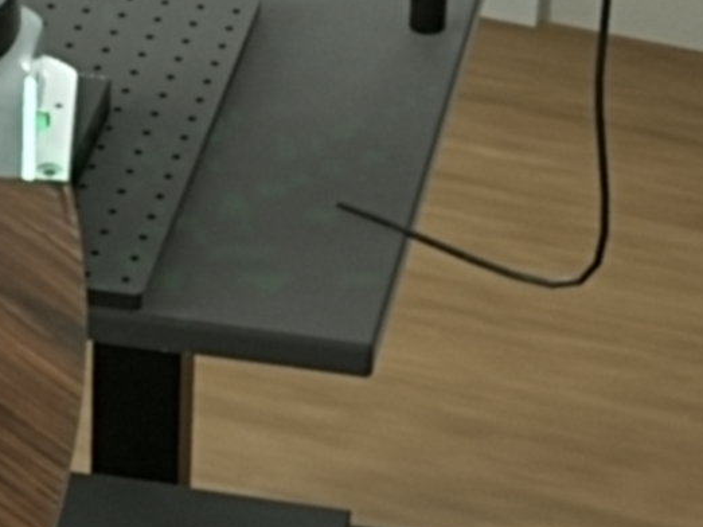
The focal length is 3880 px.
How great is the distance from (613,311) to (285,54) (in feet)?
4.299

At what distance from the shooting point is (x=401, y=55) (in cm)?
269.5

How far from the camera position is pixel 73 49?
8.710 ft

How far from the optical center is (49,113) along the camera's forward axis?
249.8 cm

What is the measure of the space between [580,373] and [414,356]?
16.5 cm

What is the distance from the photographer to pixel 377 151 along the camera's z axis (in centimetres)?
258.4

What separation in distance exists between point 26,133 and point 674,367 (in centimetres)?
156.9

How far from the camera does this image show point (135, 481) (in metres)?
3.319

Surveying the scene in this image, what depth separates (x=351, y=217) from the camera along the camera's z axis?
98.94 inches

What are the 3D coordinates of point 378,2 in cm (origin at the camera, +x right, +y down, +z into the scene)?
(1.9, -18.6, 275.9)

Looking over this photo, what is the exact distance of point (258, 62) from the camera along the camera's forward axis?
2677 mm

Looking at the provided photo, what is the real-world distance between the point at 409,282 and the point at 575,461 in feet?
1.120

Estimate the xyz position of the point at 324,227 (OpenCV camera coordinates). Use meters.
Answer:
(-0.017, -0.023, 2.500)

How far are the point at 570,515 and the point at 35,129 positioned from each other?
4.316 ft

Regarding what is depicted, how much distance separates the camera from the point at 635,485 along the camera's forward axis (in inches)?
145.37

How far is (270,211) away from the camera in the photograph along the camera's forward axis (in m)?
2.514

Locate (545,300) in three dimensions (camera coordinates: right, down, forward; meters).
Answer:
(0.197, 0.038, 3.957)

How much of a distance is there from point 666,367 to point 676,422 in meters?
0.095
